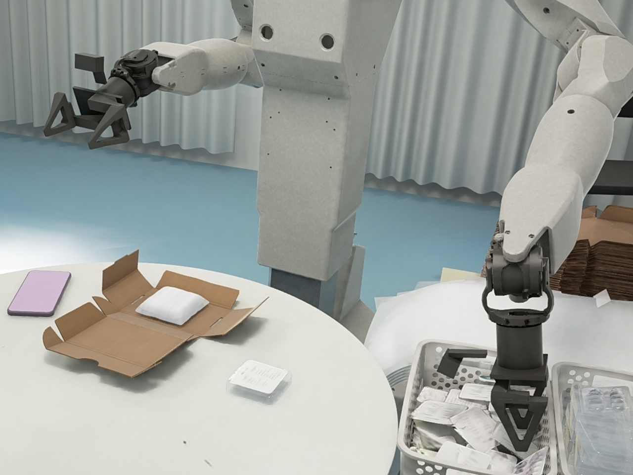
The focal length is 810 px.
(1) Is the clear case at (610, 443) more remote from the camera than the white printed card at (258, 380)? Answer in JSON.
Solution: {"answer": false}
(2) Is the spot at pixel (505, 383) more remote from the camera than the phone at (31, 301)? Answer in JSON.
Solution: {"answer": false}
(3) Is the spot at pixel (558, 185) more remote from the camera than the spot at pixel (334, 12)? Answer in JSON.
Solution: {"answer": false}
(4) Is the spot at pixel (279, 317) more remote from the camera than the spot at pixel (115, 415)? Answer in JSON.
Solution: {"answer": true}
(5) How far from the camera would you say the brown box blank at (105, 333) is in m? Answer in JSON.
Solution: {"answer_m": 1.189}
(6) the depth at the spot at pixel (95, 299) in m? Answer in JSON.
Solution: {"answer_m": 1.251}
